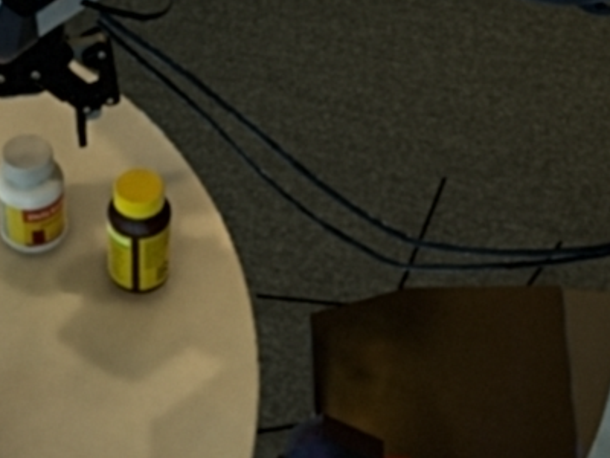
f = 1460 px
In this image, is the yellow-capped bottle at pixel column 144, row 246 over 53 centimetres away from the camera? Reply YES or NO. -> YES
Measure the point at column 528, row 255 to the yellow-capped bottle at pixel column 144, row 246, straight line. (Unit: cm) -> 43.0
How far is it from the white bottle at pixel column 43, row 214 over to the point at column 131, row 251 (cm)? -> 8.6
